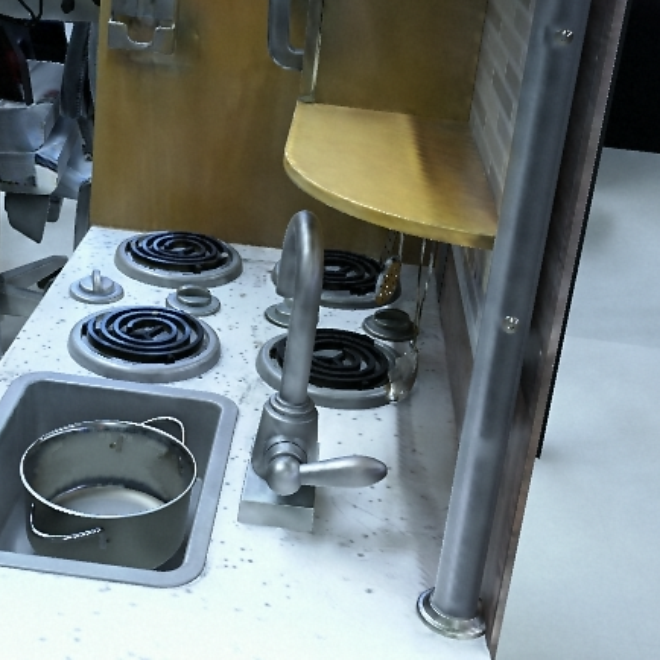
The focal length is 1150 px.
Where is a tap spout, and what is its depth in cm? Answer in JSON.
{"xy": [309, 274], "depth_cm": 76.1}
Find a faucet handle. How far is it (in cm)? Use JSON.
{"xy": [338, 475], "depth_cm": 75.0}
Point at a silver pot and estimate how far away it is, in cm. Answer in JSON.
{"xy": [130, 466], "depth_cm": 90.7}
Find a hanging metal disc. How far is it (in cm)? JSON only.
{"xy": [408, 377], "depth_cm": 83.8}
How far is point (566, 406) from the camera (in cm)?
219.2
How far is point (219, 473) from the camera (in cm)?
83.0
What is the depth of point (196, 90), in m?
1.222
